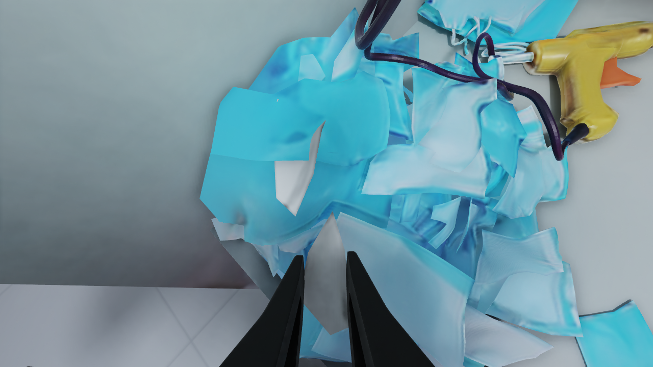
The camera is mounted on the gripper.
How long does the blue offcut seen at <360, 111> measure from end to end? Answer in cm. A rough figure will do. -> 11
